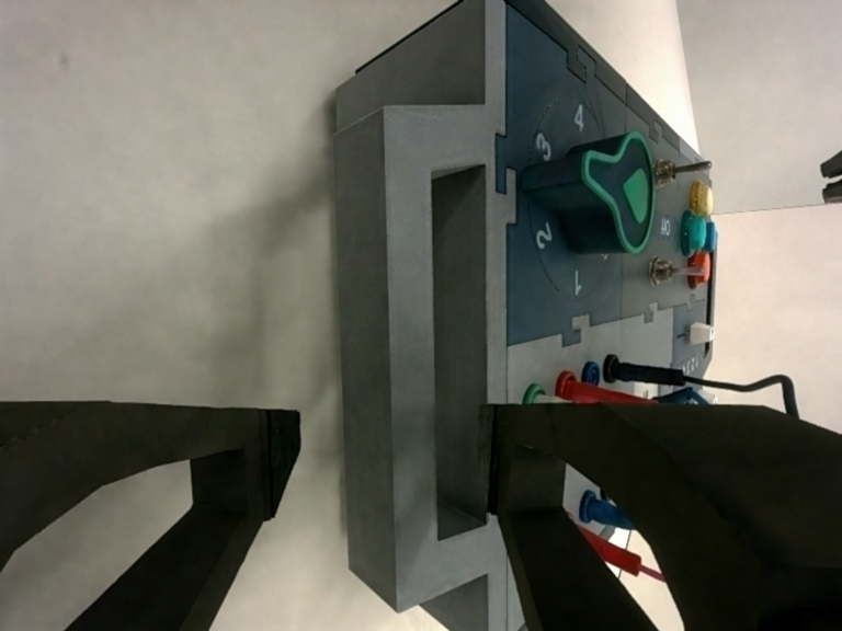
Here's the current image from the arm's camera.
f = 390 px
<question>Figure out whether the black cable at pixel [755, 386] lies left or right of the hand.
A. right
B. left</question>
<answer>A. right</answer>
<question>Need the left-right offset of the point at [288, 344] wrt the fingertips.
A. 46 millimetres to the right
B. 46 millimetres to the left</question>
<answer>B. 46 millimetres to the left</answer>
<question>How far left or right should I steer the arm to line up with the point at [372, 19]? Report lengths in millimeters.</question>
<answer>14 millimetres to the left.</answer>
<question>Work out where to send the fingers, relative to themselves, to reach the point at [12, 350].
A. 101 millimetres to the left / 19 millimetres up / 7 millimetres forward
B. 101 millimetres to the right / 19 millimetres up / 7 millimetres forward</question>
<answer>A. 101 millimetres to the left / 19 millimetres up / 7 millimetres forward</answer>
